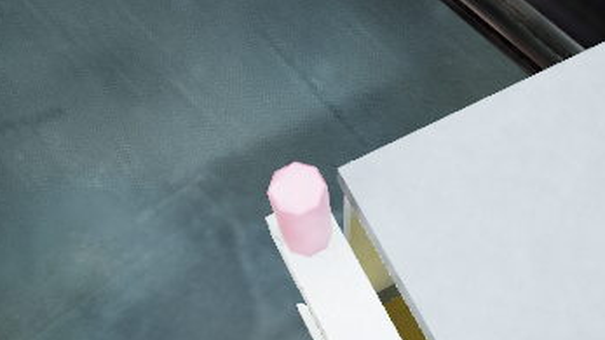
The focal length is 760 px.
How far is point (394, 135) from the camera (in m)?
0.369
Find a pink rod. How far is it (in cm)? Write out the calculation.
Pixel: (295, 217)
Opposite edges: (275, 218), (329, 200)
Size in pixels = √((329 - 275)² + (218 - 200)²) = 57 px
Physical size ≈ 1.2 cm
Distance from the camera = focal length · physical size / size in pixels = 760 · 1.2 / 57 = 16.0 cm
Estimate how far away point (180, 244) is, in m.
0.343
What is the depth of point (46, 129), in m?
0.366
